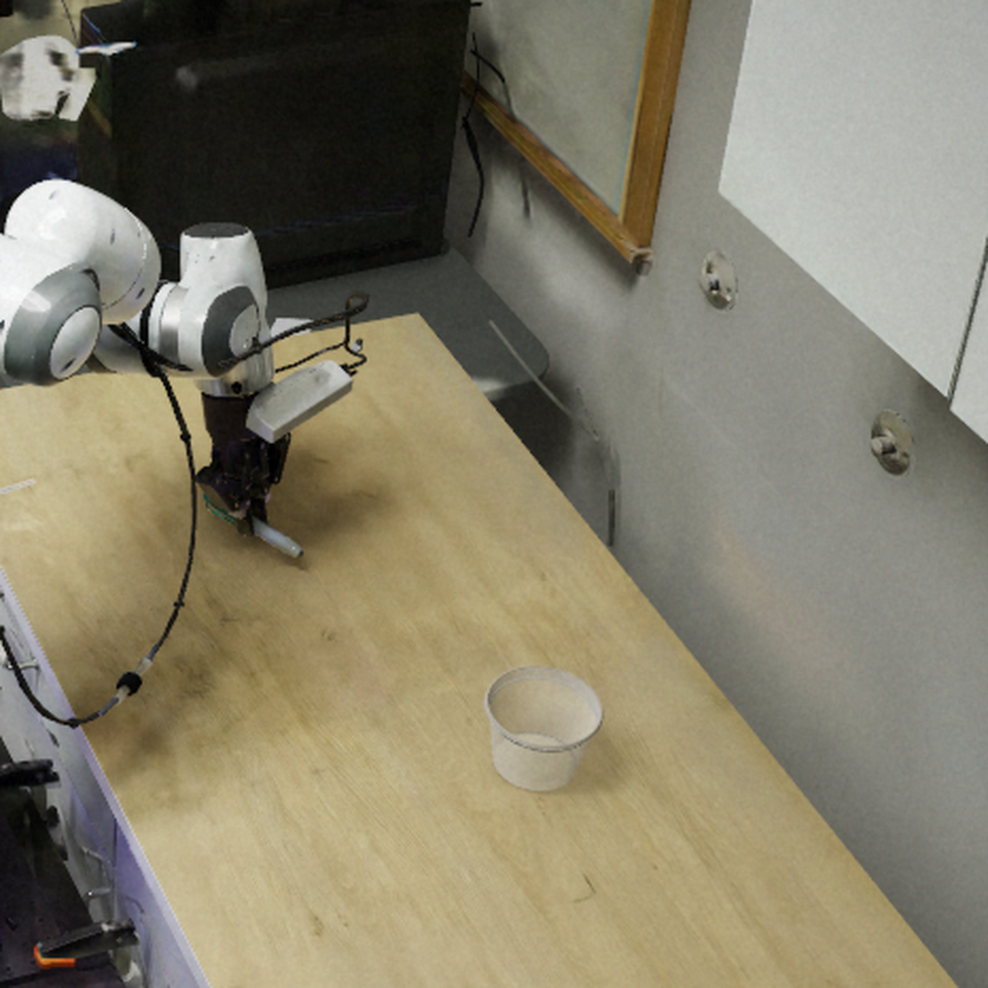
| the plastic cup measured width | 11 cm |
